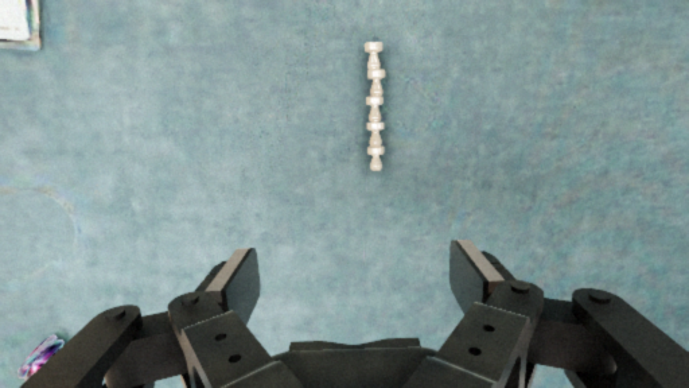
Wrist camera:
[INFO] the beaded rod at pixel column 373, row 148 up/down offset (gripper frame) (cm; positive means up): +3
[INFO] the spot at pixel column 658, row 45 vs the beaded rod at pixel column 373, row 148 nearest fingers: beaded rod
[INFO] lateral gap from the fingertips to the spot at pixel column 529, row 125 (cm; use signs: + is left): -12
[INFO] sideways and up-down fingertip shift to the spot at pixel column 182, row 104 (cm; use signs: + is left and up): +12, +6
